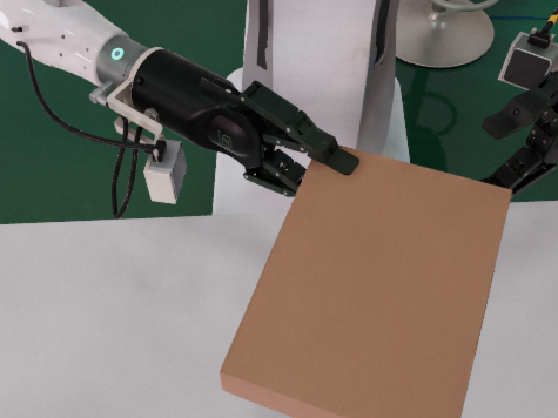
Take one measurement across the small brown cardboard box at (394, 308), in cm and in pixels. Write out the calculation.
Physical size ~ 17.4 cm
Opposite edges: (260, 274), (480, 331)
Size in the image = sqrt((480 - 260)**2 + (331 - 274)**2) = 227 px
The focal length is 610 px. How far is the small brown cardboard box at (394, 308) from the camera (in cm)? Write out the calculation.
Depth = focal length * physical size / size in the image = 610 * 17.4 / 227 = 46.8 cm
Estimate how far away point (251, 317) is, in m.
0.47
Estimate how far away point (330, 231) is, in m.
0.51
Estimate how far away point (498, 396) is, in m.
0.68
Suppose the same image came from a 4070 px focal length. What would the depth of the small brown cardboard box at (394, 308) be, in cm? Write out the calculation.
Depth = focal length * physical size / size in the image = 4070 * 17.4 / 227 = 312.0 cm
